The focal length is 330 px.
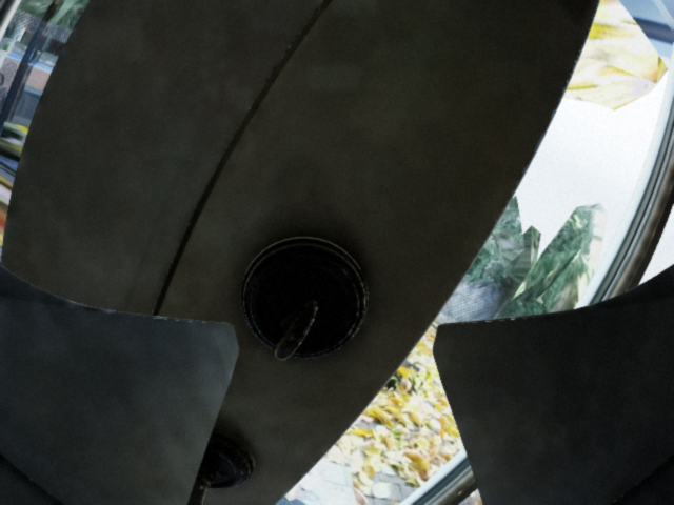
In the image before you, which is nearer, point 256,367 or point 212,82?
point 212,82

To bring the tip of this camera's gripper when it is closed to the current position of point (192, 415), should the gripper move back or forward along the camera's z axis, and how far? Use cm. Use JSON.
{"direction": "back", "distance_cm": 3.5}

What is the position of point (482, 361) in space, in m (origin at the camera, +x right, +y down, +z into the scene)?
(0.032, 0.024, 0.064)

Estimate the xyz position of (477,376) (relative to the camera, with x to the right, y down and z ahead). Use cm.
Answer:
(3.2, 2.8, 6.6)

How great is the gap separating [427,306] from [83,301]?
0.198 meters

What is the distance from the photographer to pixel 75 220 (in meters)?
0.141

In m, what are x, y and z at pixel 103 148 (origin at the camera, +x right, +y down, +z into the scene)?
(-0.121, -0.054, 0.133)

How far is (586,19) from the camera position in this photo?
5.05 inches

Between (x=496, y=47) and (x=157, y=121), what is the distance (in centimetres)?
17.6

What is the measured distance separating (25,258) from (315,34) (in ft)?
0.715

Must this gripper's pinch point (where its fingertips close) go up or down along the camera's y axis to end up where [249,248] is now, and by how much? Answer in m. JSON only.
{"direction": "up", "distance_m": 0.028}

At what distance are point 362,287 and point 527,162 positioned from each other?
0.110m

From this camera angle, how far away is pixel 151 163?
138mm

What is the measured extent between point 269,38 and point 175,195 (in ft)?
0.285

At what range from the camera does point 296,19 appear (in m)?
0.126

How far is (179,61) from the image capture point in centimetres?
12.6

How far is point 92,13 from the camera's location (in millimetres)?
112

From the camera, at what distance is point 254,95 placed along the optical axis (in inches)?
5.28

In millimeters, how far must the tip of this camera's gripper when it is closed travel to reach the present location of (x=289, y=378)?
89

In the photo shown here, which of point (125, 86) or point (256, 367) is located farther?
point (256, 367)

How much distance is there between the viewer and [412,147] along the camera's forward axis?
0.477ft

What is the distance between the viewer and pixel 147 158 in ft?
0.450

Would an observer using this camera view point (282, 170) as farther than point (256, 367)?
No

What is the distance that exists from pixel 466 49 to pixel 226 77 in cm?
11.8

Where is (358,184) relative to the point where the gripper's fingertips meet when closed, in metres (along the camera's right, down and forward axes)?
(0.010, -0.058, 0.050)
